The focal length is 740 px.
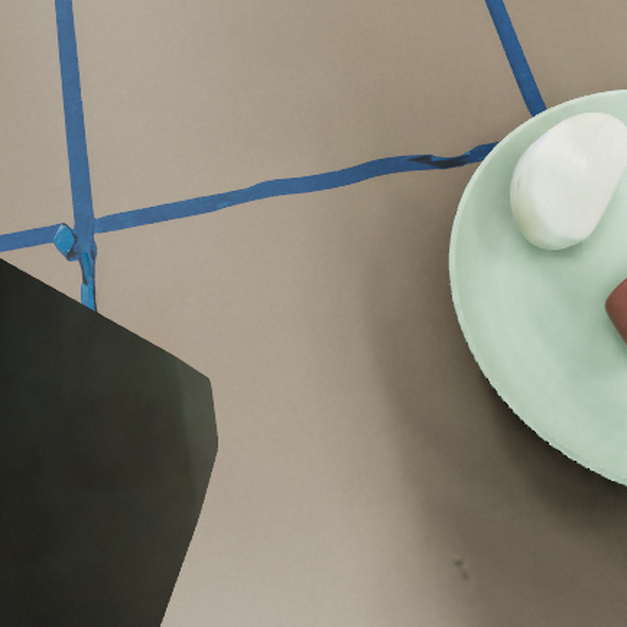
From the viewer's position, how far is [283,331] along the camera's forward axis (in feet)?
1.12

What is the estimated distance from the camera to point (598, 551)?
0.959ft

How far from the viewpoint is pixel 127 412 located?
69 mm

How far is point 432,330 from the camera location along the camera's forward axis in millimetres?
337

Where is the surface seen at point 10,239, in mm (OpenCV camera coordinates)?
(-147, -36, 372)

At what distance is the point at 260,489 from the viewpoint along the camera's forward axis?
314 millimetres

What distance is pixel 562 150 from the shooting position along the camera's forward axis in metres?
0.32

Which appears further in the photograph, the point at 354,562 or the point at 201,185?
the point at 201,185

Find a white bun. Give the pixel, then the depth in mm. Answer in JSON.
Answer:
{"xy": [582, 172], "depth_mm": 314}

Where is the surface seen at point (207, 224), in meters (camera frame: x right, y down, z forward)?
(-0.052, -0.044, 0.368)

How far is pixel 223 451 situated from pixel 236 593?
58 mm

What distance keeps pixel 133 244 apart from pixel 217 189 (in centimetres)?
4.9

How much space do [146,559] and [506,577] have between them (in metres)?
0.25

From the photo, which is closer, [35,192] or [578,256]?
[578,256]

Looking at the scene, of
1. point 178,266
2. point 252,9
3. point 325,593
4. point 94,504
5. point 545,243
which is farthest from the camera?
point 252,9

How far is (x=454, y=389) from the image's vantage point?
32.5 centimetres

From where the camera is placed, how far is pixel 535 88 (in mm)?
389

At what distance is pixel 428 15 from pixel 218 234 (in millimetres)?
178
